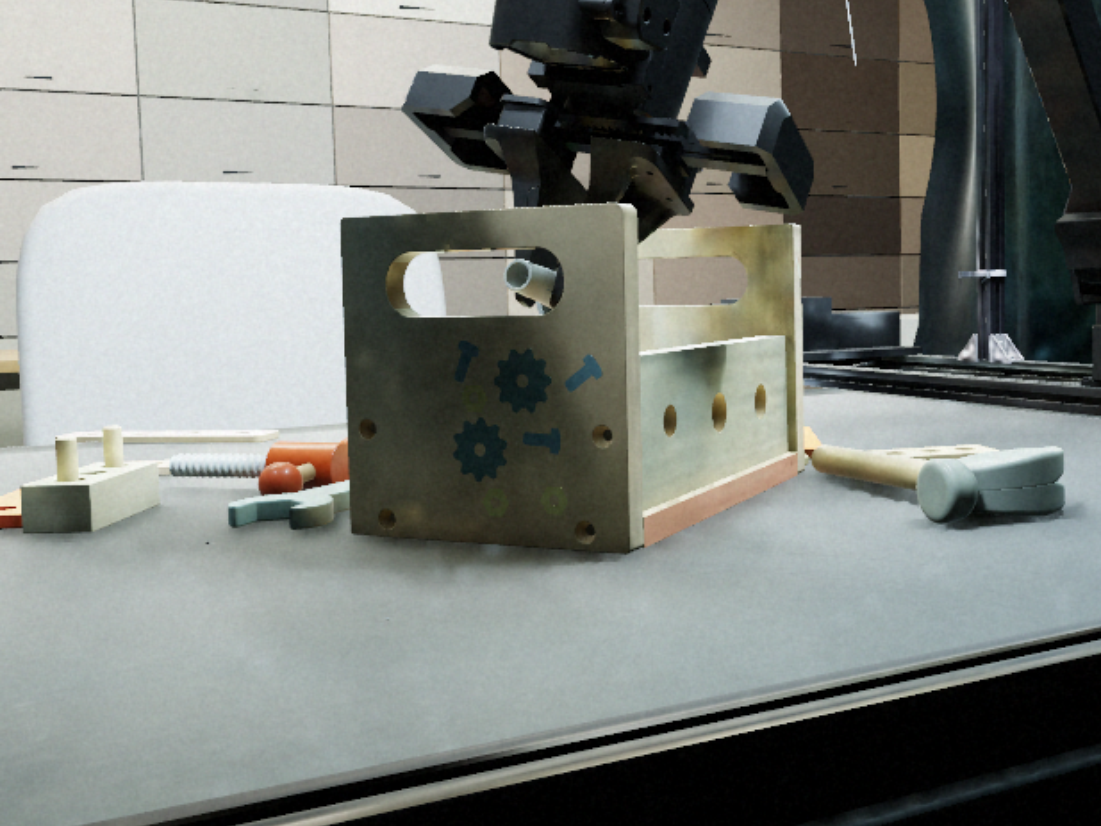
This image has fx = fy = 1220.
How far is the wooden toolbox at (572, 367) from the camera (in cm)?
44.8
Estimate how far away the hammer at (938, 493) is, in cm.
48.1
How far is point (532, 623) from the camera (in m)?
0.36
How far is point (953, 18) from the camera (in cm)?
139.8
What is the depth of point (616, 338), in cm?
43.9
